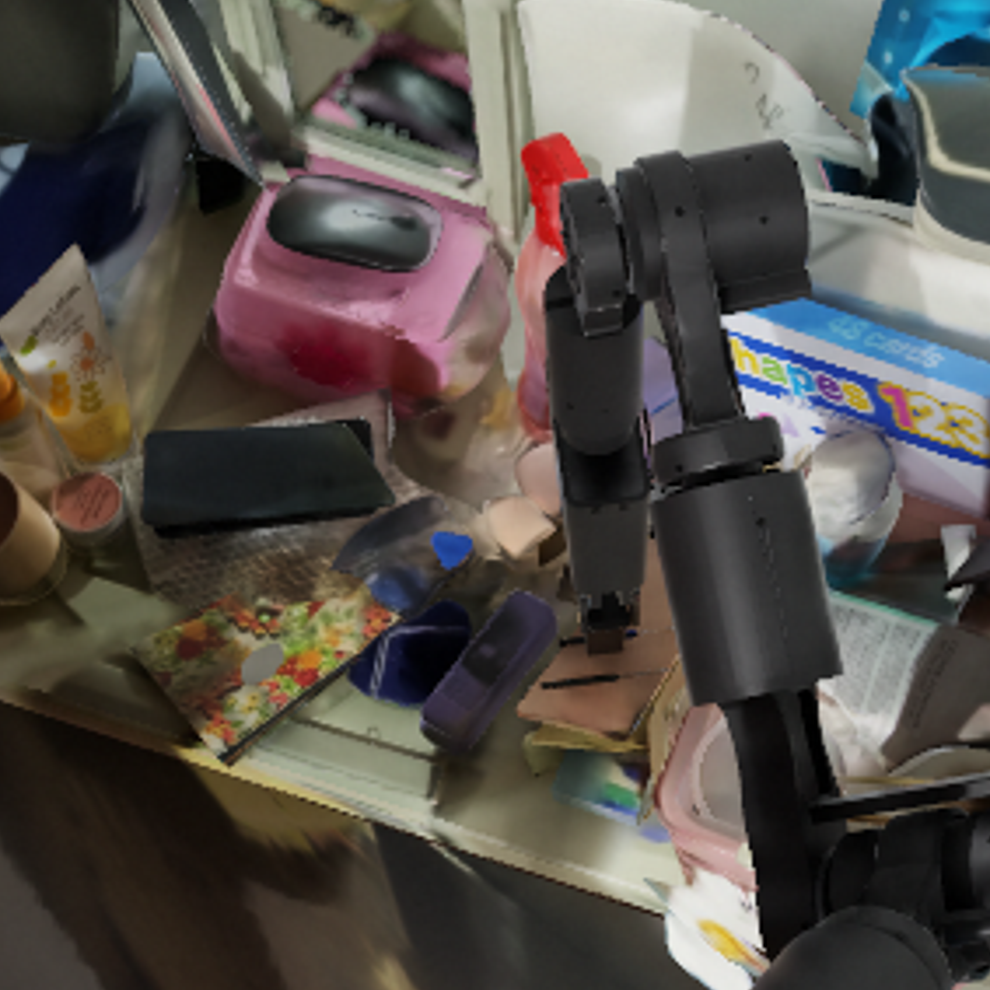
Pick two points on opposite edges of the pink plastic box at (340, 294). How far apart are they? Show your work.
Real size ≈ 18.9 cm
Edge pixels: (224, 268), (506, 332)
Size in the image = √((506 − 224)² + (332 − 268)²) = 289 px
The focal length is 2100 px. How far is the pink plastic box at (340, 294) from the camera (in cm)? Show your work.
Distance = focal length × real size / size in the image = 2100 × 18.9 / 289 = 137.3 cm
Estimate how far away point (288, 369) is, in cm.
140.2
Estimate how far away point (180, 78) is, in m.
1.426
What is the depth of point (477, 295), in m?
1.380
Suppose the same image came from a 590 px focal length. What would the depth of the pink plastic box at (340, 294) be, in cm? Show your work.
Distance = focal length × real size / size in the image = 590 × 18.9 / 289 = 38.6 cm
